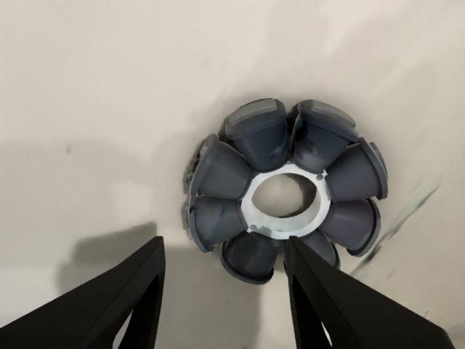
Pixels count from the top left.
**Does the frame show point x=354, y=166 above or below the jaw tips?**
Above

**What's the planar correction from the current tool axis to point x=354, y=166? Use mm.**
Right by 52 mm, up by 21 mm

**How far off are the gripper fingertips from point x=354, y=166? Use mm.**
62 mm

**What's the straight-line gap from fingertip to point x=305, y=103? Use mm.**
66 mm

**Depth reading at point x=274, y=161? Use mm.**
169 mm

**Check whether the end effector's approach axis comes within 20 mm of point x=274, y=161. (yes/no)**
No

